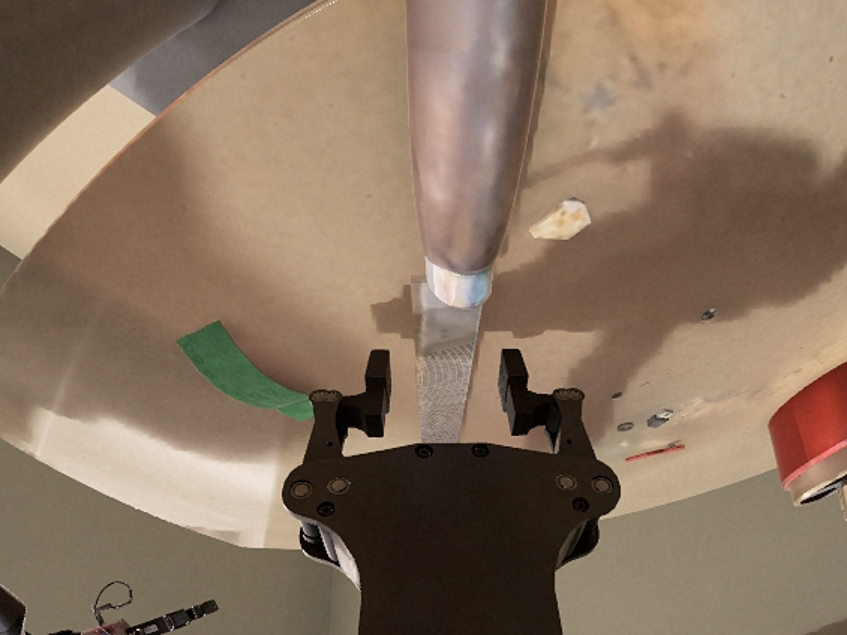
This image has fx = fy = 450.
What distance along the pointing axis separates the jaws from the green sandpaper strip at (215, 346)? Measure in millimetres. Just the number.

26

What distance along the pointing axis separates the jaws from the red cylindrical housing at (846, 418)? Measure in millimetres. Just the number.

12

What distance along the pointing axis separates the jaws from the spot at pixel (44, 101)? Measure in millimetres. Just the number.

121

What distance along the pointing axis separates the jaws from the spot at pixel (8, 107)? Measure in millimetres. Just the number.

79

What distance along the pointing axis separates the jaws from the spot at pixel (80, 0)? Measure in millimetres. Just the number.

163

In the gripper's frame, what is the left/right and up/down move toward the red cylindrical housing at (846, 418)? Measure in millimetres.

right: 296 / down: 71

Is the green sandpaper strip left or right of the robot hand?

left

